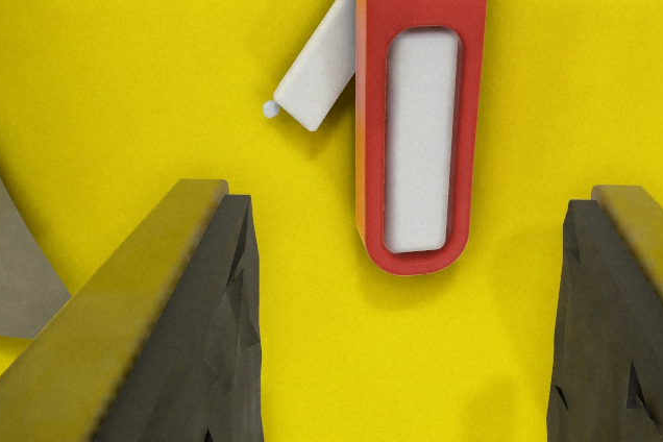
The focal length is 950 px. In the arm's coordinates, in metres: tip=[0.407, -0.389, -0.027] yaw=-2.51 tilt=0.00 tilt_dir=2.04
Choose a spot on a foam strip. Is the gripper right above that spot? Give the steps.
Foam strip: pixel (329, 46)
Going straight down, the gripper lands at: (403, 219)
Offset right in the picture ~ -0.008 m
Offset up in the picture ~ 0.018 m
Picture right, in the arm's axes = (cos(yaw), sin(yaw)) = (cos(-2.51), sin(-2.51)) = (-0.807, -0.590)
Picture up, in the arm's axes = (-sin(yaw), cos(yaw)) = (0.590, -0.807)
Move = offset right * picture right + offset up * picture up = -0.008 * (-0.807, -0.590) + 0.018 * (0.590, -0.807) = (0.017, -0.010) m
Target = tip + move = (0.407, -0.389) + (0.017, -0.010) = (0.424, -0.399) m
Length of the move = sqrt(0.017**2 + (-0.010)**2) = 0.01972 m
Lined up (within 0.02 m)? 0.01972 < 0.02, so yes
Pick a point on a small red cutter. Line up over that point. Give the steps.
Small red cutter: pixel (397, 66)
Going straight down, the gripper lands at: (403, 219)
Offset right in the picture ~ -0.001 m
Offset up in the picture ~ 0.017 m
Picture right, in the arm's axes = (cos(yaw), sin(yaw)) = (cos(-2.51), sin(-2.51)) = (-0.807, -0.590)
Picture up, in the arm's axes = (-sin(yaw), cos(yaw)) = (0.590, -0.807)
Move = offset right * picture right + offset up * picture up = -0.001 * (-0.807, -0.590) + 0.017 * (0.590, -0.807) = (0.011, -0.013) m
Target = tip + move = (0.407, -0.389) + (0.011, -0.013) = (0.418, -0.402) m
Length of the move = sqrt(0.011**2 + (-0.013)**2) = 0.017 m
Already lined up (within 0.02 m)? 0.017 < 0.02, so yes
